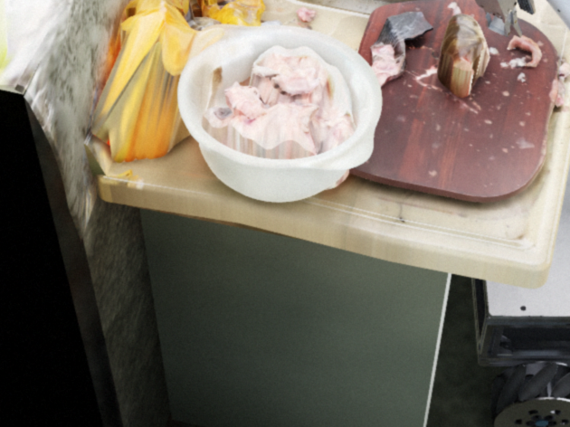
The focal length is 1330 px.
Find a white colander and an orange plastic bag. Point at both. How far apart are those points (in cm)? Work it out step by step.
White colander: pixel (246, 179), depth ≈ 165.6 cm
Orange plastic bag: pixel (123, 118), depth ≈ 170.1 cm
Difference across the image ≈ 18.0 cm
Depth difference = 170.1 - 165.6 = 4.5 cm
Straight-line distance = sqrt(difference across the image^2 + depth difference^2) = sqrt(18.0^2 + 4.5^2) = 18.6 cm
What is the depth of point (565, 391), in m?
2.35
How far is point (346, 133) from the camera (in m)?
1.69
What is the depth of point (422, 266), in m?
1.70
